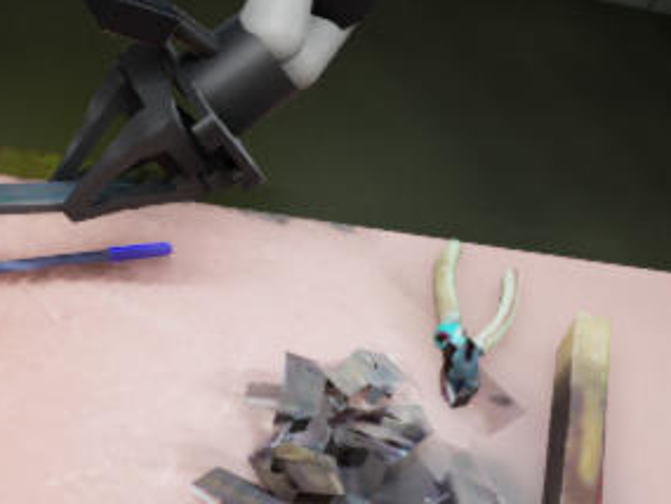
**Find the real distance, not the image one, between the point at (158, 137) and the grey metal scraps at (382, 441).**
22.1cm

**What's the distance from my viewpoint to the point at (158, 137)?**
85.0cm

**What's the camera's distance to the pliers at (453, 340)?**
103.3cm

**camera-to-point at (450, 257) minus camera-to-grey metal scraps at (382, 441)?**
18.4cm

**Depth estimate for the point at (446, 363), please.**
101.5cm

**How far from the camera would you say the point at (594, 392) is?**
99.4cm

